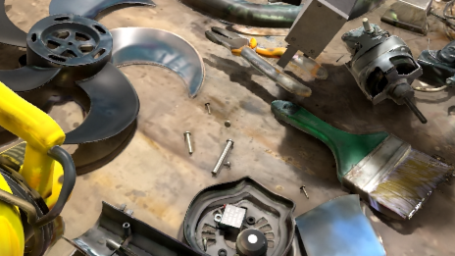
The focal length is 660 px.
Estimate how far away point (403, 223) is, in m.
0.746
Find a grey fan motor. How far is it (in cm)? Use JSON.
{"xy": [384, 57], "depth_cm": 82.2}
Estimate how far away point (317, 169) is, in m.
0.798
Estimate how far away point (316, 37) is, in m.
0.734
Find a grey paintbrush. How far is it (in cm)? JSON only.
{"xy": [414, 20], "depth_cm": 98.5}
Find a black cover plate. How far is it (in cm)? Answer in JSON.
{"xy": [199, 202], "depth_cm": 74.1}
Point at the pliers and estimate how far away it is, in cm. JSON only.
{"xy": [272, 73], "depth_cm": 85.2}
